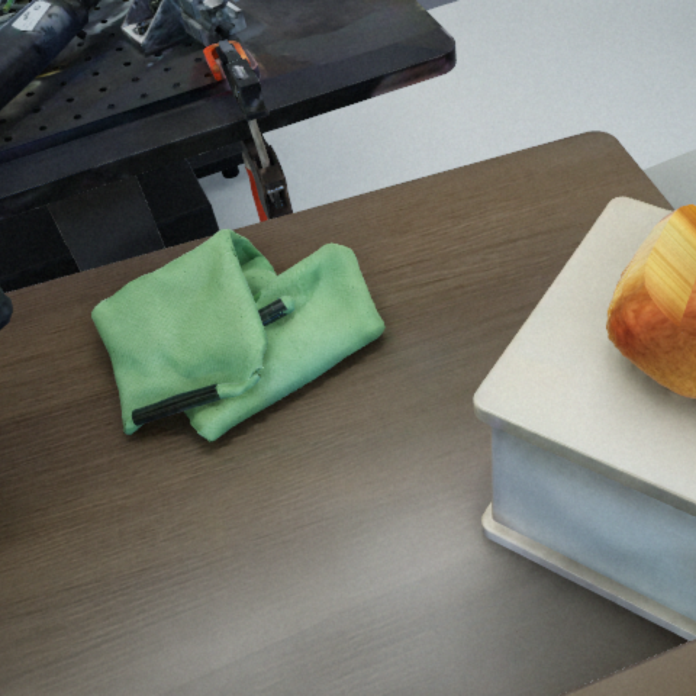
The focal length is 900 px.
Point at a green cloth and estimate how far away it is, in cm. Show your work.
Pixel: (224, 354)
Edges: (118, 392), (355, 255)
Size in pixels = √((355 - 118)² + (392 - 255)²) = 274 px
Real size ≈ 15.6 cm
Depth = focal length × real size / size in pixels = 900 × 15.6 / 274 = 51.2 cm
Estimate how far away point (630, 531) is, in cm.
38.7
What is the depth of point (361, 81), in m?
0.70
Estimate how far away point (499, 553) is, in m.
0.45
